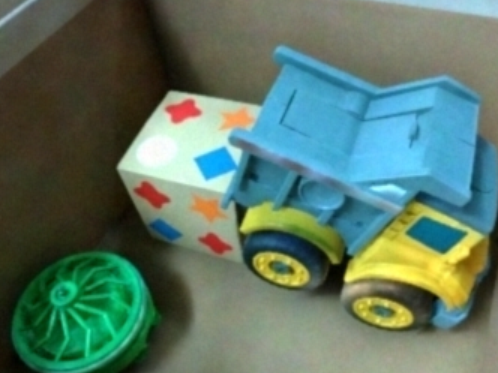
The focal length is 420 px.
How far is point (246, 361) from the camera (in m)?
0.17
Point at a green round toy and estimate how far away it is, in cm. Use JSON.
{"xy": [62, 342], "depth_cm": 15.3}
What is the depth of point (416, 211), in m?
0.12
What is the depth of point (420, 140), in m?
0.12
